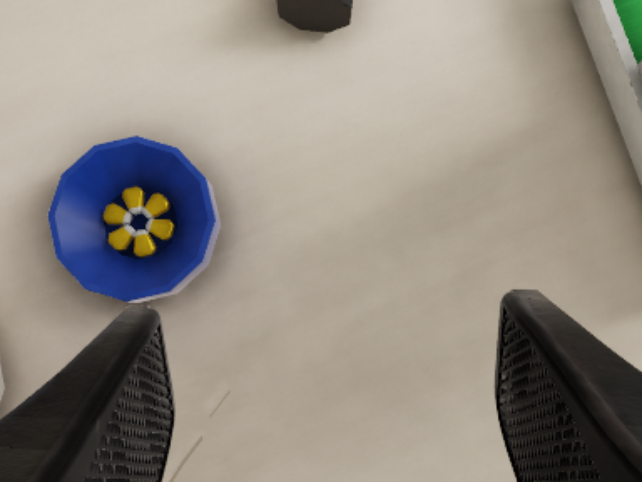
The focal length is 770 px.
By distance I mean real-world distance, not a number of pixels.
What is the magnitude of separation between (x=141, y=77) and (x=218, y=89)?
3.0cm

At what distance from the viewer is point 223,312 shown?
29.1cm

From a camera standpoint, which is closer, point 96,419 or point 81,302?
point 96,419

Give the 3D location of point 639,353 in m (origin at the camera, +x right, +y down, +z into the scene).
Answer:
(0.121, 0.043, 0.290)

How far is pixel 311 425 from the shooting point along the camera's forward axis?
28.6 cm

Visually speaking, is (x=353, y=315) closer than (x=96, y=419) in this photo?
No

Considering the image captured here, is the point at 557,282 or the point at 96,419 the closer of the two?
the point at 96,419

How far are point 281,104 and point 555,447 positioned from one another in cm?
22.0

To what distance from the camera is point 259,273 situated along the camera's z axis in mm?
293

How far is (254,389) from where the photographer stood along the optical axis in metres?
0.29

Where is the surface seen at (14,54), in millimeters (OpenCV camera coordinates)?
(-120, -73, 302)

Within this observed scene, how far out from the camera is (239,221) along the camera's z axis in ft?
0.97

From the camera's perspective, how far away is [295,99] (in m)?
0.30

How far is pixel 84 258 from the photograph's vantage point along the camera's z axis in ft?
0.91

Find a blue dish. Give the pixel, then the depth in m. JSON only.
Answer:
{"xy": [122, 158], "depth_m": 0.281}

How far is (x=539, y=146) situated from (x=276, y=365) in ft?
0.43

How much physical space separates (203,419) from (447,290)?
0.341 ft

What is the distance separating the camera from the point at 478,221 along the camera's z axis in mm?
295
